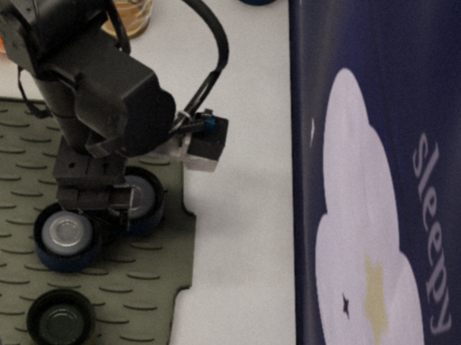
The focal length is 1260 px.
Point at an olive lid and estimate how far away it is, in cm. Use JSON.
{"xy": [62, 325], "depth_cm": 116.8}
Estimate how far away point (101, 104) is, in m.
0.976
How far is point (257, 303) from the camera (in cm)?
121.5
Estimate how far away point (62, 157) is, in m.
1.090
